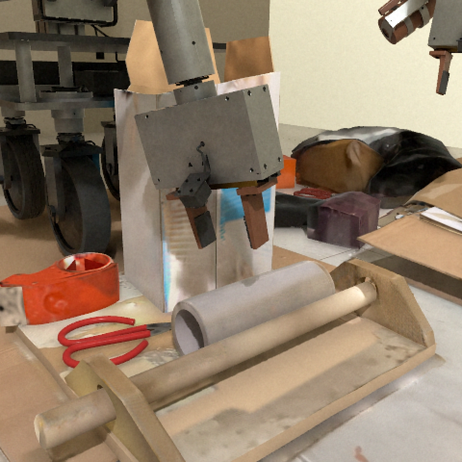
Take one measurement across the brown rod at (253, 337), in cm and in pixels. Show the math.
Physical size ≈ 3.0 cm
Edge pixels: (250, 328), (260, 354)
Size in the image = √((260 − 250)² + (354 − 328)²) = 28 px
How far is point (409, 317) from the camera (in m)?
0.625
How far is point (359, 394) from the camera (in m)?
0.537
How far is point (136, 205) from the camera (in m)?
0.706
